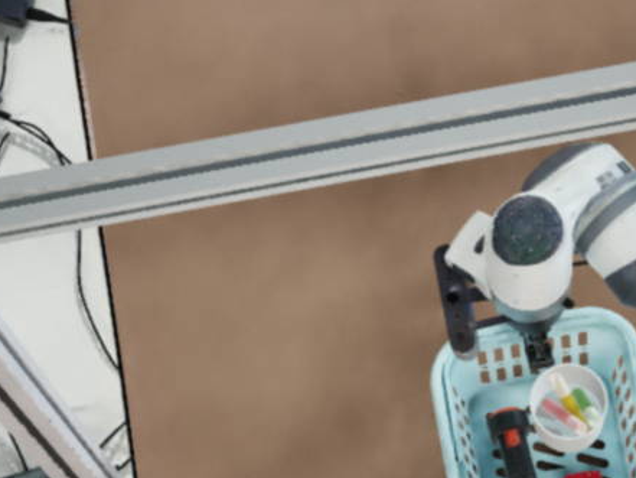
Work out how far point x=423, y=474 is from the red marker @ x=550, y=405. Roughly is fine. Answer in a sentence.
Answer:
My estimate is 0.2 m.
At what distance from the camera does point x=133, y=83 appear? Roughly is fine. Tell me briefly.
Answer:
Close to 2.9 m.
the depth at point x=185, y=16? Roughly is fine. Tell me briefly.
Answer:
Close to 2.9 m.
How long would a straight line from point x=619, y=55 to point x=227, y=234 be? Roughly is fine. Answer in a sentence.
Answer:
It comes to 0.5 m.
What's the distance from my viewpoint to the red marker @ x=550, y=405? Roughly is fine. Tell me briefly.
Answer:
2.7 m or so.
Need depth of point x=312, y=15 from the camera. Roughly is fine. Answer in a sentence.
Answer:
It's about 2.9 m away.
Point x=133, y=83 and point x=279, y=122: distance? Roughly is fine. Tell me briefly.
Answer:
Roughly 0.2 m in a straight line.
